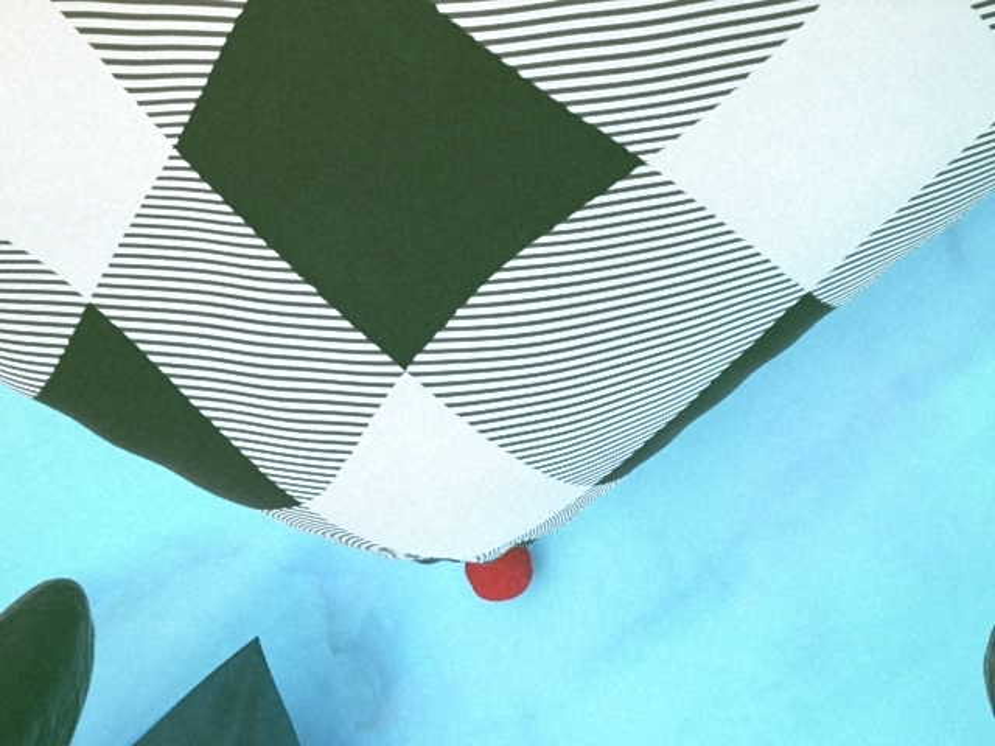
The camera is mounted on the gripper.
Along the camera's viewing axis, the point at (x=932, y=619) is 447 millimeters out.
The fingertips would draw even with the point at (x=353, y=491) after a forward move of 224 millimeters.
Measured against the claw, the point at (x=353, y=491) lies left.
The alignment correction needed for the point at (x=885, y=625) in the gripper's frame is 146 millimeters right and 242 millimeters down.
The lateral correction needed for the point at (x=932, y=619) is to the right.
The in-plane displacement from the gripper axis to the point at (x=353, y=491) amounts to 50 millimeters left and 150 millimeters down.
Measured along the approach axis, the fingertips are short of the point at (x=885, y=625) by 262 millimeters.
